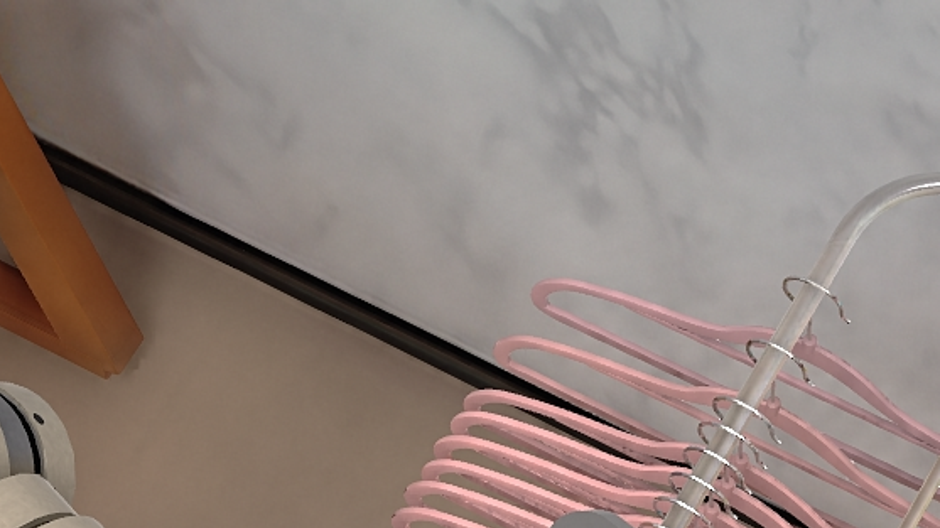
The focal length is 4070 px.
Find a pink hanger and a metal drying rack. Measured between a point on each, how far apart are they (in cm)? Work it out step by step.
Pink hanger: pixel (741, 334), depth ≈ 264.4 cm
Metal drying rack: pixel (871, 211), depth ≈ 256.2 cm
Gap across the image ≈ 10.7 cm
Depth gap = 264.4 - 256.2 = 8.2 cm
Distance = √(gap across the image² + depth gap²) = √(10.7² + 8.2²) = 13.5 cm
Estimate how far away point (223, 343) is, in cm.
352.3
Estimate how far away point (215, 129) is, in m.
3.36
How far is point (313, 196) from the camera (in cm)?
336.5
